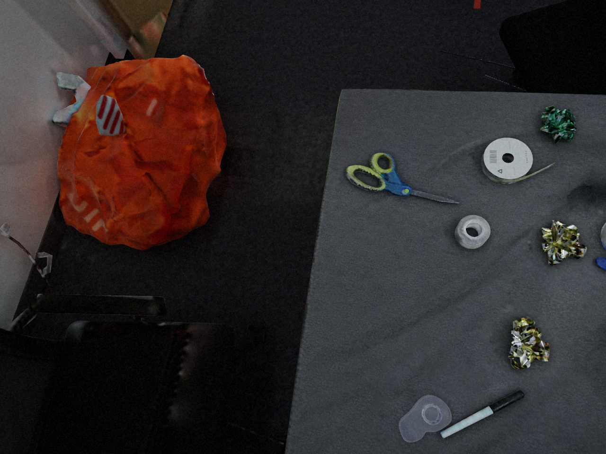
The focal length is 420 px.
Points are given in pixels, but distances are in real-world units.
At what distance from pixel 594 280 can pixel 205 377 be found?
0.81 m

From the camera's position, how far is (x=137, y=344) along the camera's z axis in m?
1.04

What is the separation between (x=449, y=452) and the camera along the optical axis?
632mm

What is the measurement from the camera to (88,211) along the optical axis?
4.911ft

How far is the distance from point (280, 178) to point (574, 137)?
106.0 cm

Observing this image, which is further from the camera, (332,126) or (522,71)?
(332,126)

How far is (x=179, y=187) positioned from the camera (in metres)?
1.33

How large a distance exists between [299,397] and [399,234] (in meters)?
0.33

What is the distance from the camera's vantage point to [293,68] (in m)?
1.80

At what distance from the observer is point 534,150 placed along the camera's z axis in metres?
0.76

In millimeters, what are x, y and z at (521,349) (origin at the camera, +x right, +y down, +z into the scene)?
(342, 193, 653)

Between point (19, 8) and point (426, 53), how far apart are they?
59.44 inches

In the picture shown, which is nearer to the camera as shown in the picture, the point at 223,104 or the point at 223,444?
the point at 223,444

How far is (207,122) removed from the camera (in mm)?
1421

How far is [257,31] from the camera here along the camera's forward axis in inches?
74.85

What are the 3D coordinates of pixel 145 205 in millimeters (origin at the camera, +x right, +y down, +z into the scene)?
(-507, -69, 1339)
